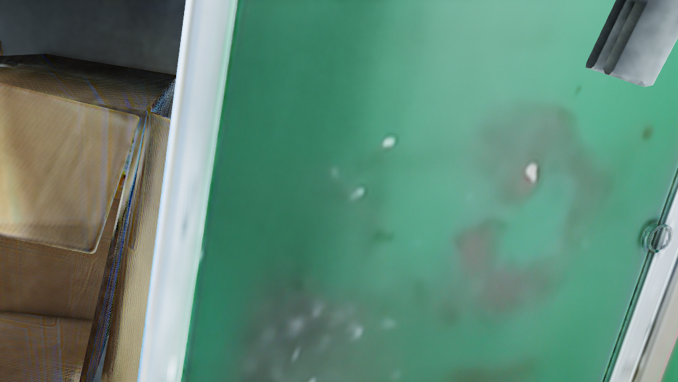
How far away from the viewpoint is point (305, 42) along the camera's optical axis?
0.208 metres

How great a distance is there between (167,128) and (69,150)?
7.2 centimetres

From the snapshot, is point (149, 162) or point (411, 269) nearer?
point (411, 269)

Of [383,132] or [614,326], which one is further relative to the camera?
[614,326]

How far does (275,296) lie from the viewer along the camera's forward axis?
23.5 centimetres

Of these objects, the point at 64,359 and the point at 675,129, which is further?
the point at 64,359

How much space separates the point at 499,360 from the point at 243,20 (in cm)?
21.7

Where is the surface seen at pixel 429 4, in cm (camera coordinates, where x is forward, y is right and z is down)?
(21.7, 3.8, -7.9)

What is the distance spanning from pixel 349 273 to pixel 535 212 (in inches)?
3.96

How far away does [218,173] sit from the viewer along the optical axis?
214 millimetres

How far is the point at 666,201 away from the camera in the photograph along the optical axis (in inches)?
10.94

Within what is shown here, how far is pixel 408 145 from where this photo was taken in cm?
23.2

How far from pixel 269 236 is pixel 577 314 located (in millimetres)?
180

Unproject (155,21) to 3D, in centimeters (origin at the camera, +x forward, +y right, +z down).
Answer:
(82.9, -29.7, -27.5)

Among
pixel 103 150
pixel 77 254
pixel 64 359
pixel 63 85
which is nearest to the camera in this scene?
pixel 103 150

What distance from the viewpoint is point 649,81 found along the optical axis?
79 mm

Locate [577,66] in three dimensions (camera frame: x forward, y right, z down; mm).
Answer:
(243, 113, -59)

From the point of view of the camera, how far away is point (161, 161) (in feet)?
1.124

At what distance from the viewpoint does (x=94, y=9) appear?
803mm

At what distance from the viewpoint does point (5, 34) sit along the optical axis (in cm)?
78.2

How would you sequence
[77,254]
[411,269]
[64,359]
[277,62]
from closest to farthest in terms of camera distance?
[277,62]
[411,269]
[64,359]
[77,254]

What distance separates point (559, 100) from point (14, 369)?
64.7cm

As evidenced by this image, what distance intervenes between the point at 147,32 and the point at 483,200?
2.436ft
